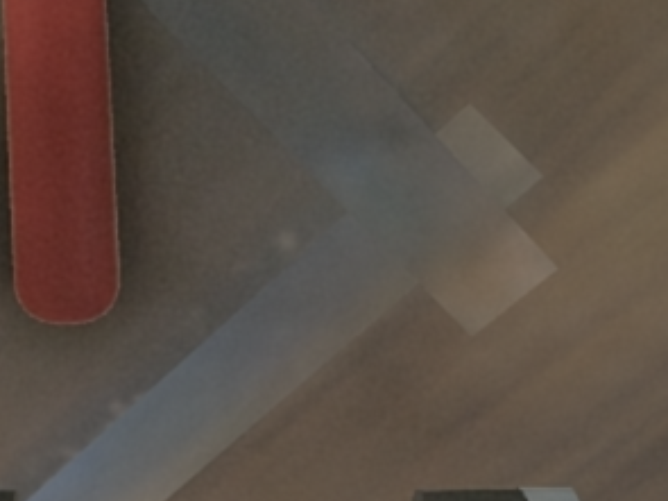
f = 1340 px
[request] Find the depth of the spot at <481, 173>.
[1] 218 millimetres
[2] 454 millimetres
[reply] [1]
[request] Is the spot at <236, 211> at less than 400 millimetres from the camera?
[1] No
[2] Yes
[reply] [2]
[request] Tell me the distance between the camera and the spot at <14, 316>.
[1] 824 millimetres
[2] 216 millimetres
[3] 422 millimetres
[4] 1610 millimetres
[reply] [2]
